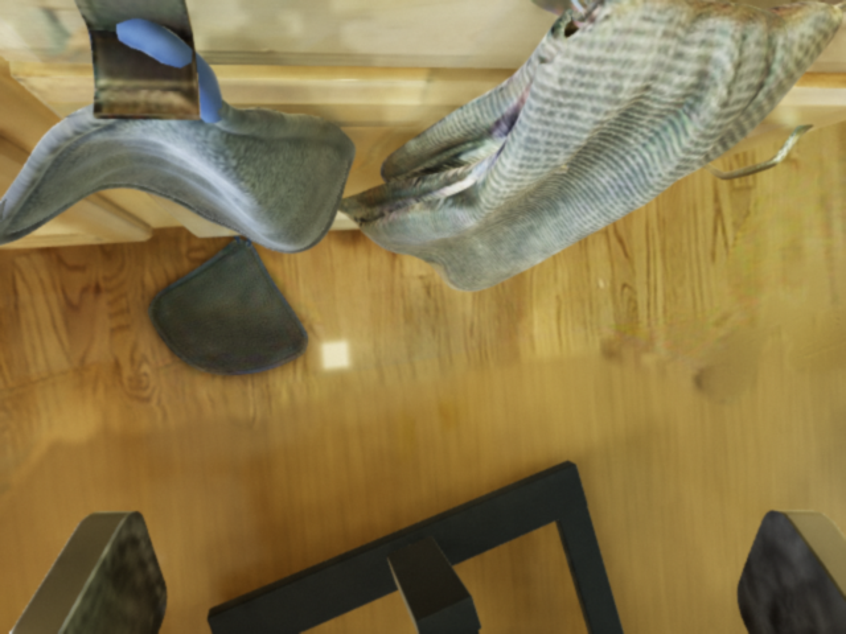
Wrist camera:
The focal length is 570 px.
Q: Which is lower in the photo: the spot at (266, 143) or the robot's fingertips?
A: the robot's fingertips
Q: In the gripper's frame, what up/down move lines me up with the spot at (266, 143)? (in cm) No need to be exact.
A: up: 2 cm
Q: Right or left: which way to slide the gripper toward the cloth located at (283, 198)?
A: left
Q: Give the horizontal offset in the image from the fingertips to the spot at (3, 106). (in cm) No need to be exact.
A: left: 22 cm
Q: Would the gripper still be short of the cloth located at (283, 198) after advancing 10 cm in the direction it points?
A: yes
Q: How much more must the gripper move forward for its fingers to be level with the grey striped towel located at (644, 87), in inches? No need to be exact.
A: 5 in
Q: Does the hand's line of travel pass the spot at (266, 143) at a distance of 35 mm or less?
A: no
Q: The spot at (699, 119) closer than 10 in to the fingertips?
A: yes
